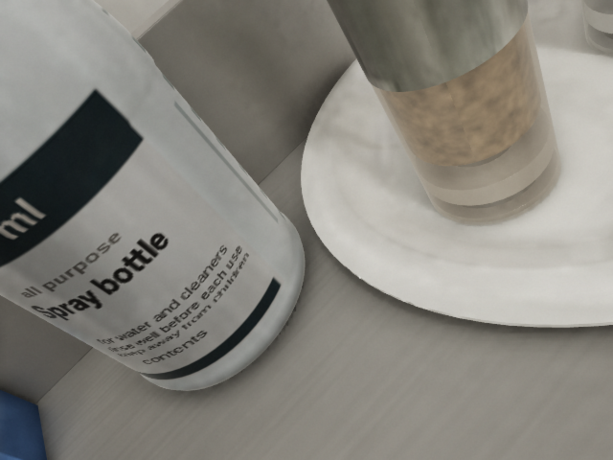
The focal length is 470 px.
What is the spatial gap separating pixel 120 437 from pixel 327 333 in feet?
0.341

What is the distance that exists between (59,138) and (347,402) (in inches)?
4.70

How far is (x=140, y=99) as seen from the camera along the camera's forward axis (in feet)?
0.458

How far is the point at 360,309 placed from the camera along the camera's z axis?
18.2 cm

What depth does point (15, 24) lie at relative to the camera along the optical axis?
11.7cm

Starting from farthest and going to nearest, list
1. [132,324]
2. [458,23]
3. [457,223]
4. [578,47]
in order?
[578,47] > [457,223] > [132,324] > [458,23]

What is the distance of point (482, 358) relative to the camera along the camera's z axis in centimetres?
14.7

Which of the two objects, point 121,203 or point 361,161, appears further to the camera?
point 361,161

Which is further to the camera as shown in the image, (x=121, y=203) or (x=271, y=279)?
(x=271, y=279)

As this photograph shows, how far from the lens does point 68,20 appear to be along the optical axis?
0.417 ft

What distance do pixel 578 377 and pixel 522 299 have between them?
0.084 ft

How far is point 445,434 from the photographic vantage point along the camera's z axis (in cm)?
13.8

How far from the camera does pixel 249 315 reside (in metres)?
0.179

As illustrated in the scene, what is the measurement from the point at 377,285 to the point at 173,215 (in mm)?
73

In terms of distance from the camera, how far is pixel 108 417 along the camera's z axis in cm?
21.6

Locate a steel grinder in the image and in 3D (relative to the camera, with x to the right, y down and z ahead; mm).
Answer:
[472,168], at (54, -20, 152)

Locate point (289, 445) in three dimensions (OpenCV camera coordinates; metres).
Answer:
(-0.006, 0.074, 0.162)

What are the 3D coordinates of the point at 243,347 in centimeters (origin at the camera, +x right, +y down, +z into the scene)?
(-2.4, 4.5, 18.3)
